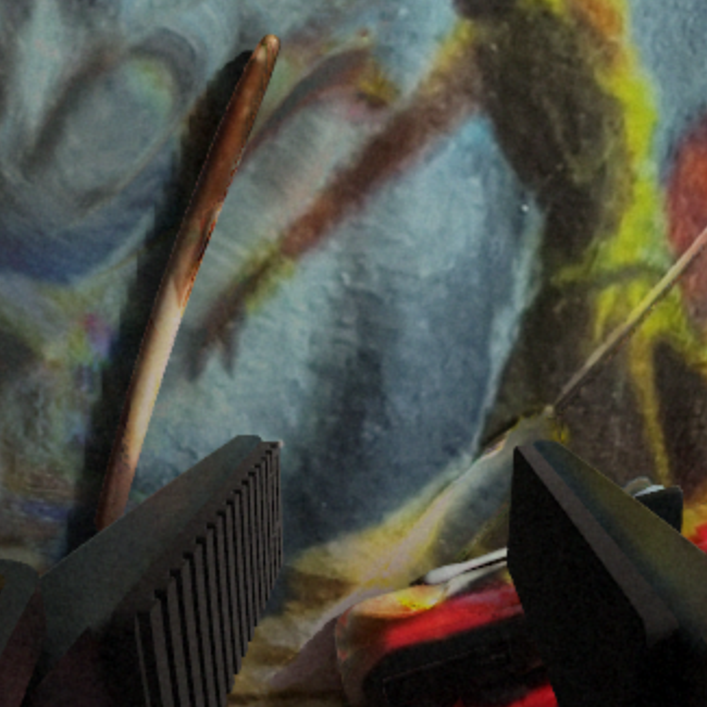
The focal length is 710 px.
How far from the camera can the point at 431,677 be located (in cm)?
18.6

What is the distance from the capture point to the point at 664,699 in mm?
45

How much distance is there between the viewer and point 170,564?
57mm

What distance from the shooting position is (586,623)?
0.196 ft

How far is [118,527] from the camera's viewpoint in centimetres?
6.5

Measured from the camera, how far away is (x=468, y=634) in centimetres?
17.6

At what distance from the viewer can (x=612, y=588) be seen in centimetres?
5.3

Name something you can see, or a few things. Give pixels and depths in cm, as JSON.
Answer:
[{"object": "thin brown rod", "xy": [133, 405], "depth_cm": 15.4}]
